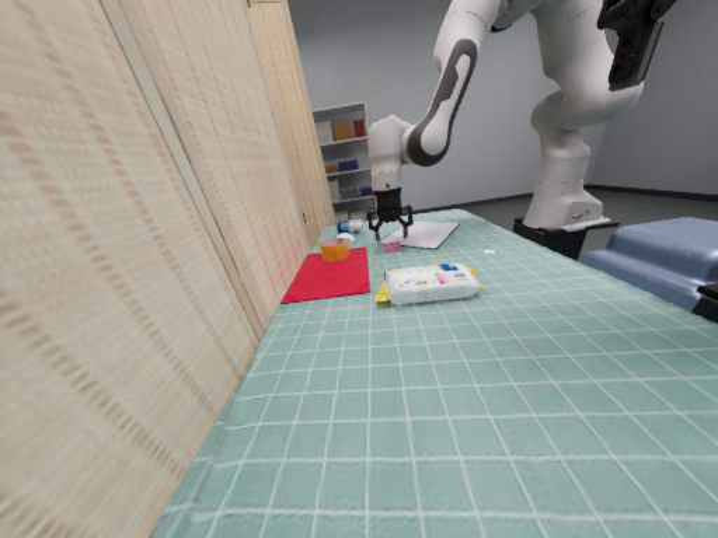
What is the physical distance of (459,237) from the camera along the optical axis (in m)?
0.76

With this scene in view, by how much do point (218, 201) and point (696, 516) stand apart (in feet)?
2.14

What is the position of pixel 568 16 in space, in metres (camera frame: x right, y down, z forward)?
(0.475, -0.573, 0.485)

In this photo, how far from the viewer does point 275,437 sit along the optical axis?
10.34 inches

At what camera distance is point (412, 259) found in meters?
0.65

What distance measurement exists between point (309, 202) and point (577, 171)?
1.10m

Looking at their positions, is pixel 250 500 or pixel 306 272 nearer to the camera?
pixel 250 500

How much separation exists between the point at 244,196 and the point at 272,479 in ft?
1.60

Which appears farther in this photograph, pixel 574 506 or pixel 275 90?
pixel 275 90

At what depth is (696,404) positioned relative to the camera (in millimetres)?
232

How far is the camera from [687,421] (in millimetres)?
221

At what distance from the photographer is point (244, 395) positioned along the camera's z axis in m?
0.32

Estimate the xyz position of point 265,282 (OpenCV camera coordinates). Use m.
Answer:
(-0.228, 0.033, 0.524)

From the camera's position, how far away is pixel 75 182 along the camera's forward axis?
201 mm

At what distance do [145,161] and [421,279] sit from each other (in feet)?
1.54

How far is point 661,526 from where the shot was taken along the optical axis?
167 millimetres

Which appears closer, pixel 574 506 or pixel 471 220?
pixel 574 506
